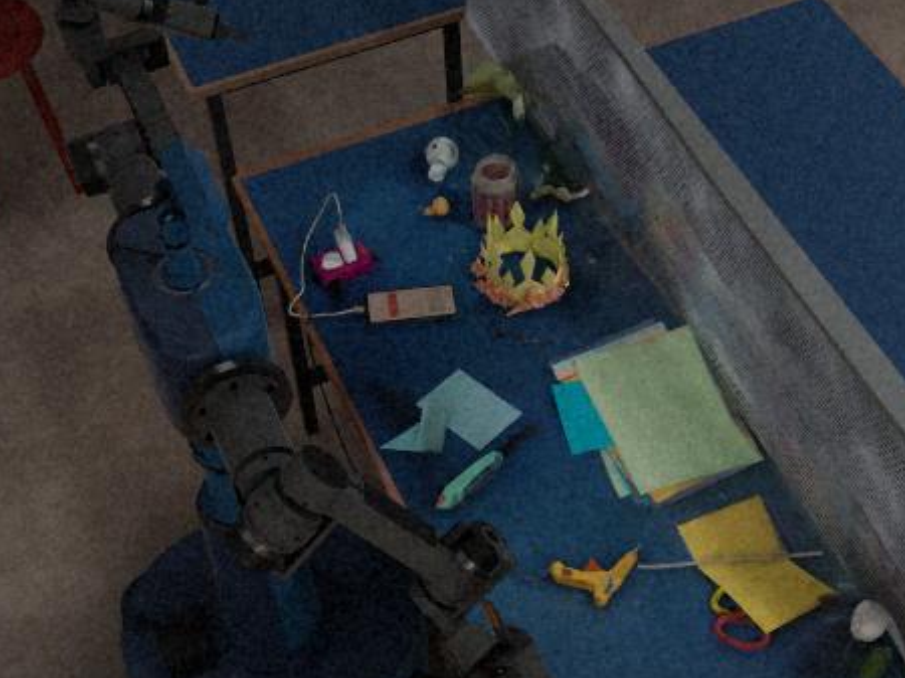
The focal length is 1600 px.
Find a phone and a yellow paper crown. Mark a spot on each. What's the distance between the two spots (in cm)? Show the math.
Phone: at (385, 302), depth ≈ 283.5 cm
Yellow paper crown: at (523, 298), depth ≈ 280.5 cm
Offset in the image plane ≈ 24.4 cm
Depth offset = 283.5 − 280.5 = 3.0 cm
Distance = √(offset in the image plane² + depth offset²) = √(24.4² + 3.0²) = 24.6 cm
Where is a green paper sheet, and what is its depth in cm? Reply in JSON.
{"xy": [684, 395], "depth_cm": 267.7}
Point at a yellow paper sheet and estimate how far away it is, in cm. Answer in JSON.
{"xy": [771, 584], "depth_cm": 245.0}
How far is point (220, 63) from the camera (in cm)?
325.7
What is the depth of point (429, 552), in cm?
215.4
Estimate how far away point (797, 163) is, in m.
3.01
